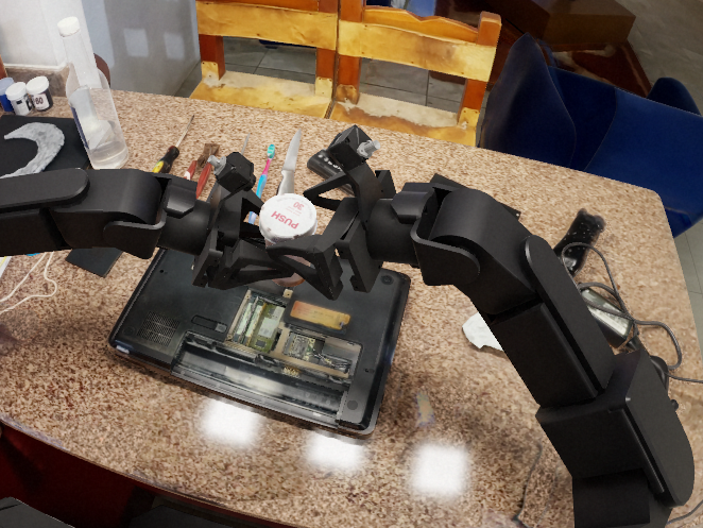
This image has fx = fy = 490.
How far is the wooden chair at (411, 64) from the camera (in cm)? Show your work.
Actual size ≈ 37.5 cm
Edge pixels: (338, 51), (488, 79)
Size in the image = √((488 − 338)² + (79 − 51)²) = 153 px
Depth = focal length × actual size / size in the image = 490 × 37.5 / 153 = 120.1 cm
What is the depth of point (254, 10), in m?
1.129
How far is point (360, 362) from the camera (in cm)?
56.5
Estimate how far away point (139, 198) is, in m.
0.443
